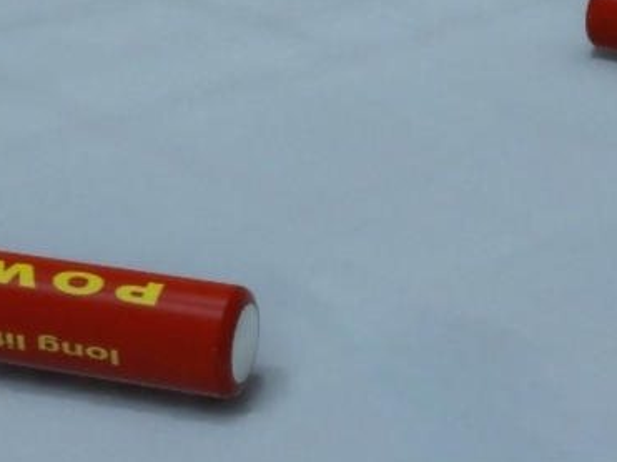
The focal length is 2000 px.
- Could you estimate how far the surface at 258,27 is from the camera?
- ~286 millimeters
- Find the distance between the surface at 128,319 and the camera.
- ~179 millimeters
- which of the surface at 478,271 and the surface at 223,93 does the camera see from farther away
- The surface at 223,93
- Which is nearest the camera out of the surface at 140,283 and the surface at 308,148?
- The surface at 140,283
